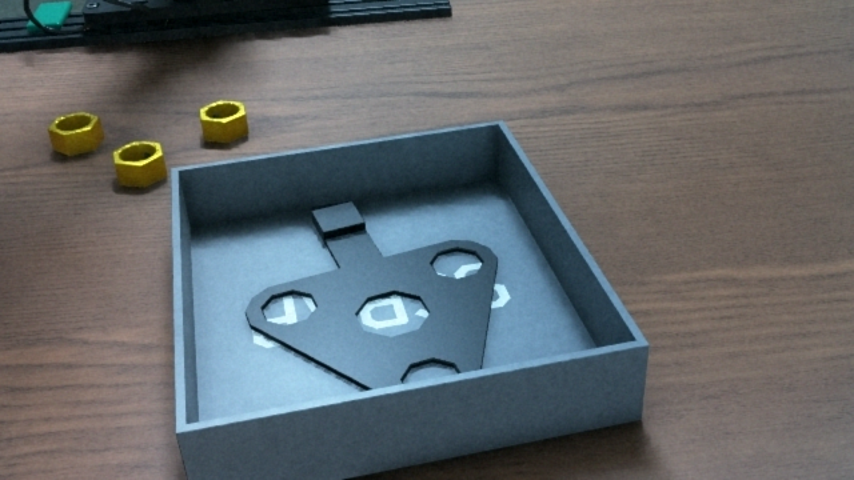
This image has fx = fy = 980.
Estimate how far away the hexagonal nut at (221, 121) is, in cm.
63.9
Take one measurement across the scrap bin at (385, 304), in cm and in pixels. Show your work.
Real size ≈ 19.4 cm
Opposite edges: (173, 335), (602, 273)
Size in pixels = √((602 - 173)² + (335 - 273)²) = 433 px
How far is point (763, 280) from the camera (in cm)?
50.3
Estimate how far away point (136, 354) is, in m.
0.48
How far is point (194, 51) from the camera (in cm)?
78.7
